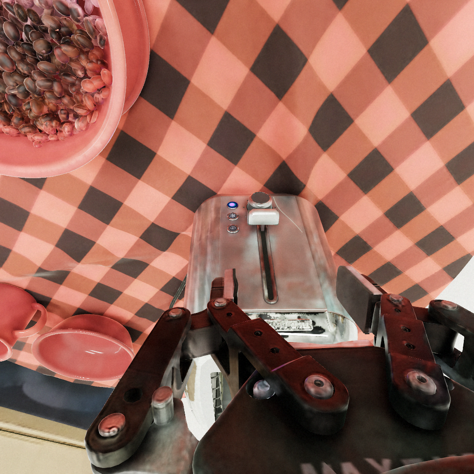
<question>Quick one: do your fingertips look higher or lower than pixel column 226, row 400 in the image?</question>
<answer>higher</answer>
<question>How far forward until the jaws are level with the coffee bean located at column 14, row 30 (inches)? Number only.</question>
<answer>1.5</answer>
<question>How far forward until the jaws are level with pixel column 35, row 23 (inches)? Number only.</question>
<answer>1.6</answer>
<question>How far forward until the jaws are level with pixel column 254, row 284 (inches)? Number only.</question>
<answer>1.7</answer>
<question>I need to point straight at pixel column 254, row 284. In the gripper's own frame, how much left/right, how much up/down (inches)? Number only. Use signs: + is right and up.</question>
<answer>[-0.6, -1.0]</answer>
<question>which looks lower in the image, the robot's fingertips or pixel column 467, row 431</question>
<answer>pixel column 467, row 431</answer>
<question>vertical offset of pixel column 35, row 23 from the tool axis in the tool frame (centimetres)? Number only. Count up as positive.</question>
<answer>14.7</answer>
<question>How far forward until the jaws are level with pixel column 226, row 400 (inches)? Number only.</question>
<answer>3.9</answer>
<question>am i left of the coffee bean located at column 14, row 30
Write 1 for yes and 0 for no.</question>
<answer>0</answer>
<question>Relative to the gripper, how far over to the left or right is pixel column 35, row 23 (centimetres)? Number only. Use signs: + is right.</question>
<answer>-14.7</answer>
